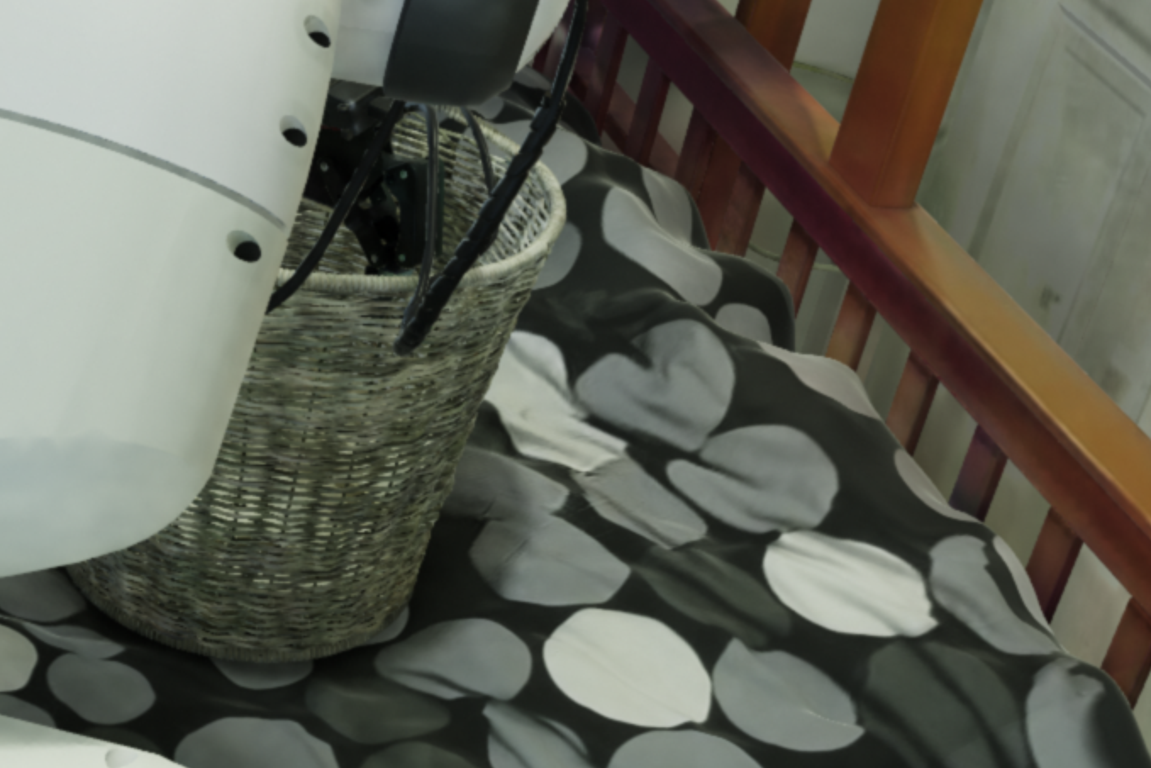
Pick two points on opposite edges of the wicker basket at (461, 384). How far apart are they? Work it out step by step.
Real size ~ 33.3 cm
Edges: (184, 650), (558, 183)
Size in the image = sqrt((558 - 184)**2 + (650 - 183)**2) = 598 px
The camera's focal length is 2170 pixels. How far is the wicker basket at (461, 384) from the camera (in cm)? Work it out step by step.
Depth = focal length * real size / size in the image = 2170 * 33.3 / 598 = 120.8 cm
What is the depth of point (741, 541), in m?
1.422
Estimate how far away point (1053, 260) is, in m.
2.782
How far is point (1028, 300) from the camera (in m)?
2.827
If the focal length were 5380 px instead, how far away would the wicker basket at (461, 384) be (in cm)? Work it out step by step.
Depth = focal length * real size / size in the image = 5380 * 33.3 / 598 = 299.6 cm
